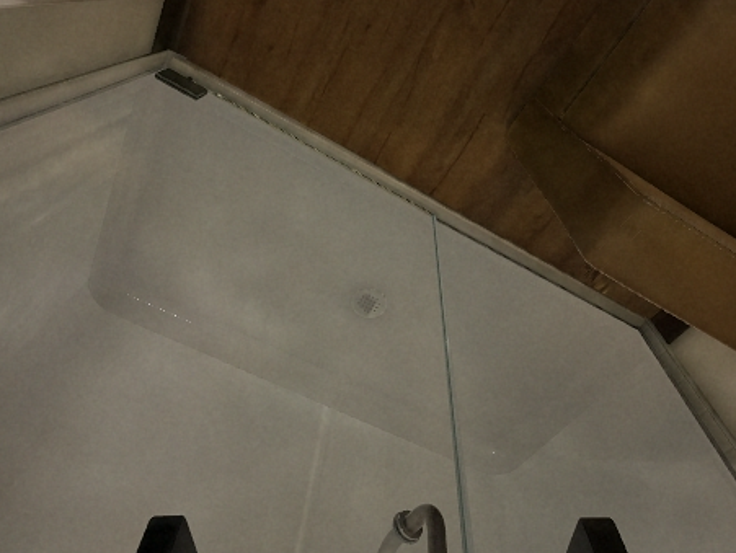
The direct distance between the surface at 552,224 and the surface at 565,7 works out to 53 cm.
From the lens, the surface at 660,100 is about 74 cm away.
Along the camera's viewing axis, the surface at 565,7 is 110 cm out.
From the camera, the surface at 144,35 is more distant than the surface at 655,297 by 39 cm.
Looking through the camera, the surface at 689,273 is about 62 cm away.
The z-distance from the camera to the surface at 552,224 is 137 cm.
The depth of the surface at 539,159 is 90 cm.
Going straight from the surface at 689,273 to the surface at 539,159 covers 37 cm.
